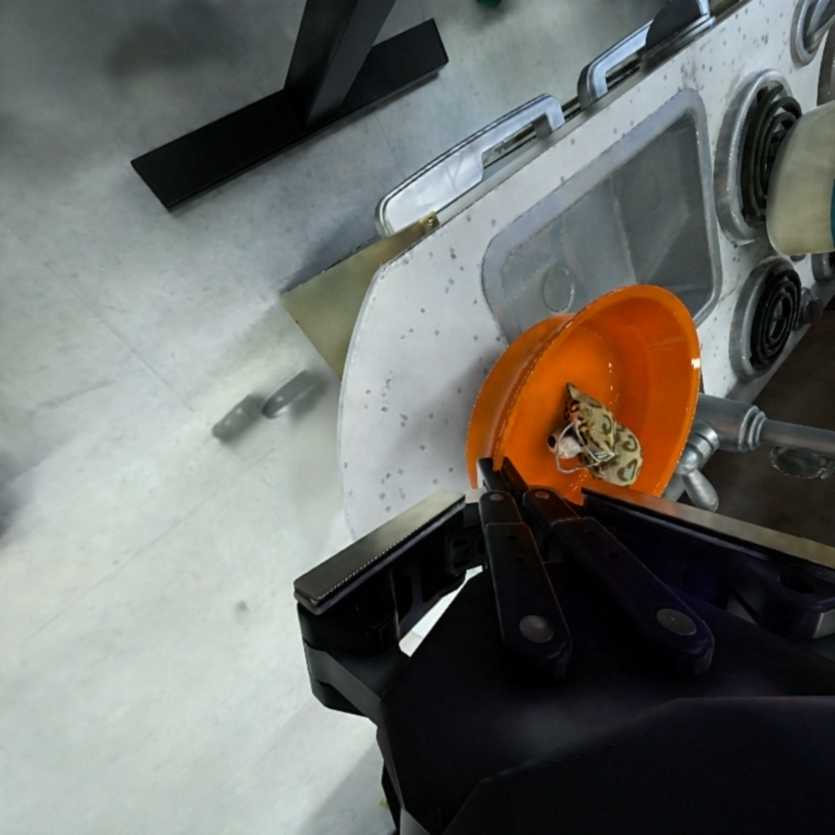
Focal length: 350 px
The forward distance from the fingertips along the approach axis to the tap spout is 9.0 cm.
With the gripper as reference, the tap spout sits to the right.
